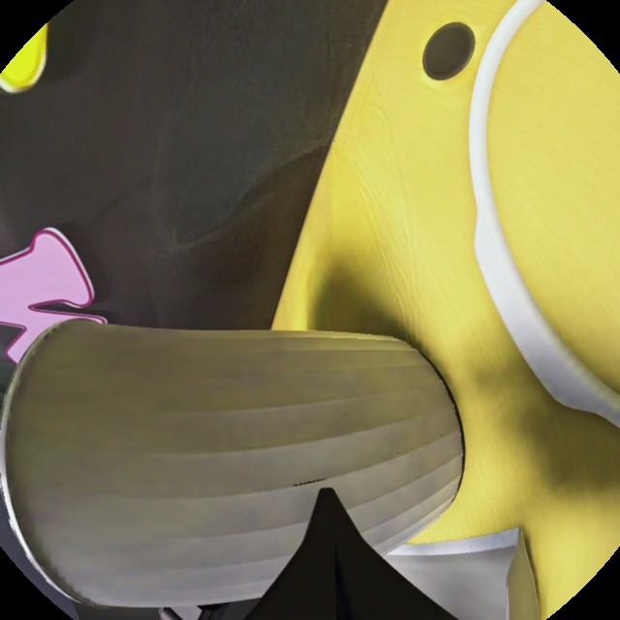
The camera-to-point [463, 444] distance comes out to 138 millimeters.
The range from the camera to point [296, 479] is 97 millimeters.
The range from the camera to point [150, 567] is 61 millimeters.
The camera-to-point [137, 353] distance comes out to 118 millimeters.
